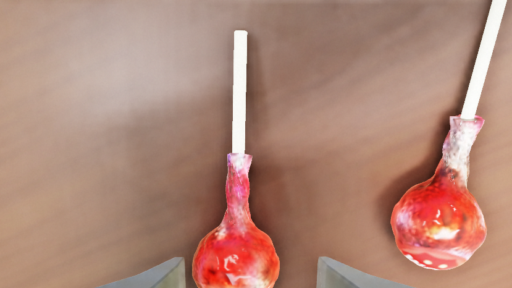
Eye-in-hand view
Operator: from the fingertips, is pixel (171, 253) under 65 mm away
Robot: yes
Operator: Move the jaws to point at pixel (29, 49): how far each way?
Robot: 63 mm left / 61 mm up
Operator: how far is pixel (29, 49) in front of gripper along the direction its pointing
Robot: 24 mm
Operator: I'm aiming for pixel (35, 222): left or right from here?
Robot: left
